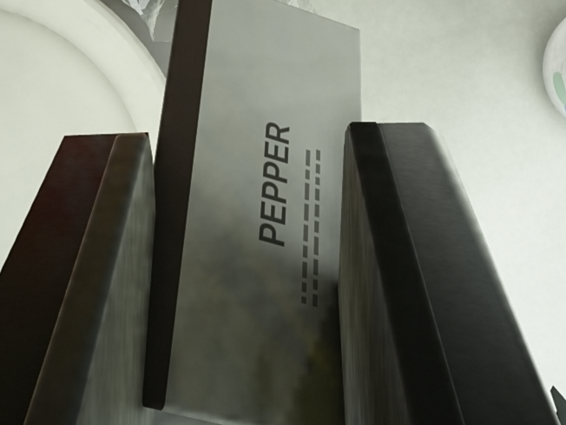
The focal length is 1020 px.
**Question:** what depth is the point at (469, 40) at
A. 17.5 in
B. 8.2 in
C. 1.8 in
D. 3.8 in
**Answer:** A

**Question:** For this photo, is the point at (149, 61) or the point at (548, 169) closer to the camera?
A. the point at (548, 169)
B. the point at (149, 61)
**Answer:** B

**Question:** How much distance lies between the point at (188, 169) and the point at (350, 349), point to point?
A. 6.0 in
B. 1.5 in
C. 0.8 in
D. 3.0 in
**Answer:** C

